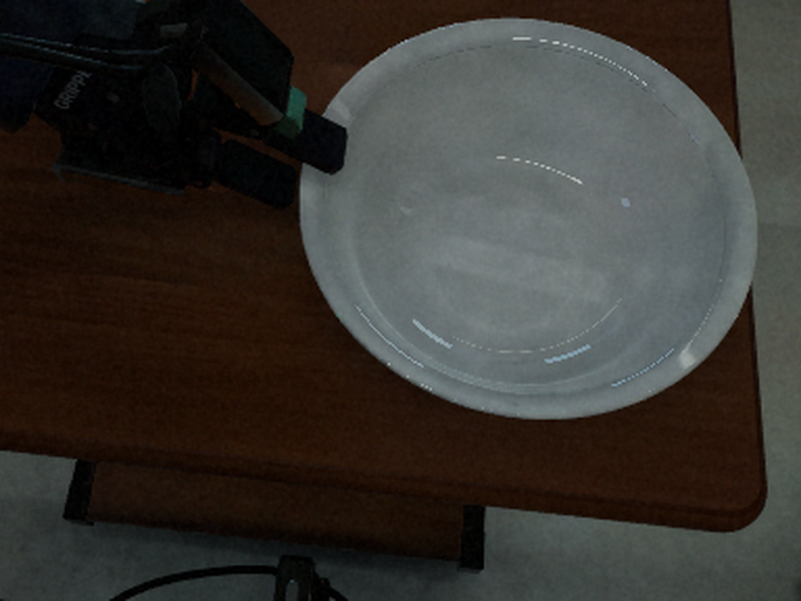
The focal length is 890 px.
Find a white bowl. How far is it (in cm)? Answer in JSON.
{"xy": [516, 286], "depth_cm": 46.5}
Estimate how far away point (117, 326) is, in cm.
46.5
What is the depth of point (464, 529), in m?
1.093
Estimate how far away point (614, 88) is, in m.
0.448
